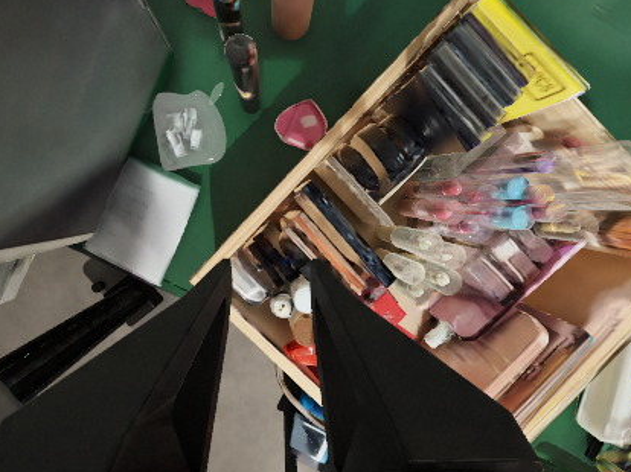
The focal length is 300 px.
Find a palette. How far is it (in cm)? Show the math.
Position in the image: (322, 209)
Edges: (302, 184), (390, 284)
Apparent size = sqrt((390 - 302)**2 + (284 - 184)**2) = 133 px
Physical size ~ 8.9 cm
Distance from the camera = focal length * physical size / apparent size = 300 * 8.9 / 133 = 20.1 cm
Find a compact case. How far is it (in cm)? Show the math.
Position in the image: (447, 96)
Edges: (422, 68), (486, 139)
Apparent size = sqrt((486 - 422)**2 + (139 - 68)**2) = 96 px
Physical size ~ 5.6 cm
Distance from the camera = focal length * physical size / apparent size = 300 * 5.6 / 96 = 17.5 cm
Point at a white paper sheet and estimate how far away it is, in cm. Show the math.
Position in the image: (147, 218)
Edges: (122, 264), (169, 170)
Apparent size = sqrt((169 - 122)**2 + (264 - 170)**2) = 105 px
Physical size ~ 10.3 cm
Distance from the camera = focal length * physical size / apparent size = 300 * 10.3 / 105 = 29.4 cm
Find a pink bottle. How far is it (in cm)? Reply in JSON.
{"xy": [293, 3], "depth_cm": 22.8}
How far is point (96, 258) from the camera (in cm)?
28.6
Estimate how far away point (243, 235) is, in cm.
19.7
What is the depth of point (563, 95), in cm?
17.5
